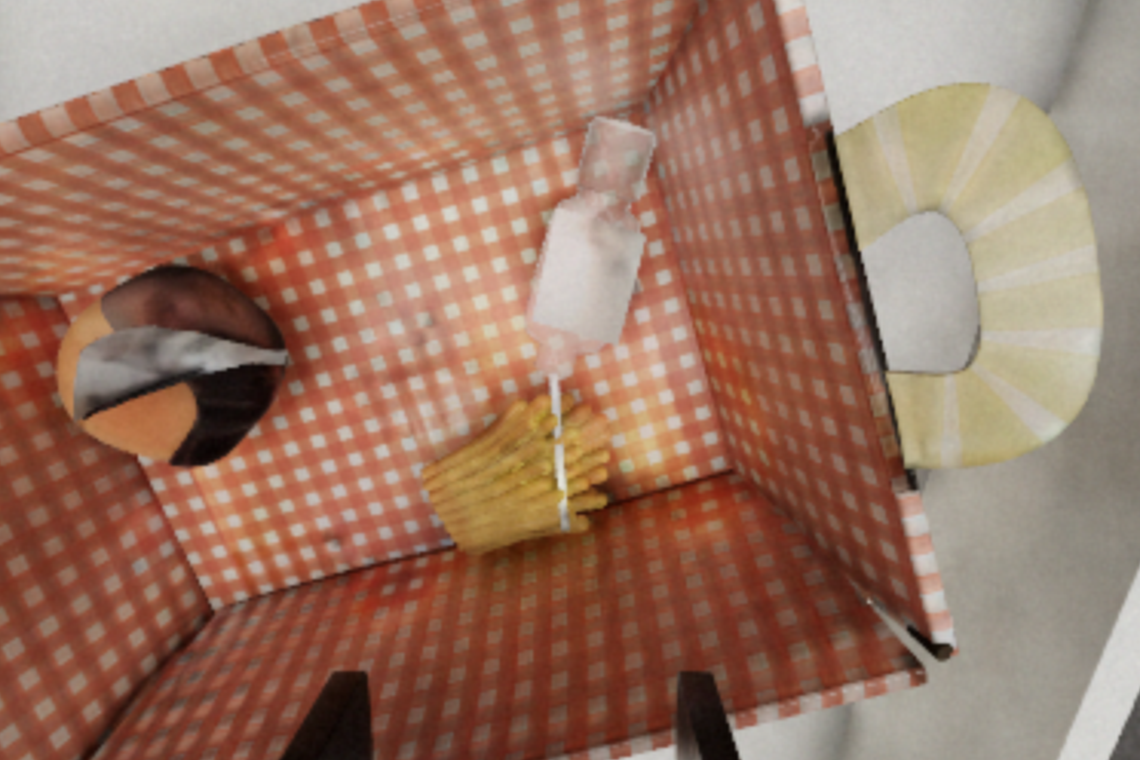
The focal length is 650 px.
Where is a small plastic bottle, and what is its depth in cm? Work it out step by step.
Position in the image: (574, 268)
Edges: (551, 400), (627, 122)
Size in the image = √((627 − 551)² + (400 − 122)²) = 288 px
Actual size ≈ 9.2 cm
Distance from the camera = focal length × actual size ÷ size in the image = 650 × 9.2 ÷ 288 = 20.8 cm
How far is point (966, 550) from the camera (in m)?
0.224
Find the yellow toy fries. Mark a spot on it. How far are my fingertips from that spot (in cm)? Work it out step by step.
Where the fingertips would meet: pixel (526, 696), depth ≈ 13.5 cm
Yellow toy fries: pixel (482, 504), depth ≈ 22.6 cm
Ahead = object depth − fingertip depth = 22.6 − 13.5 = 9.1 cm
Right of the fingertips ≈ -2.3 cm
Down from the fingertips ≈ -2.1 cm
Total distance = √(ahead² + right² + down²) = √(9.1² + (-2.3)² + (-2.1)²) = 9.6 cm
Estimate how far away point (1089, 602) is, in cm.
17.2
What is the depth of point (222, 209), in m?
0.195
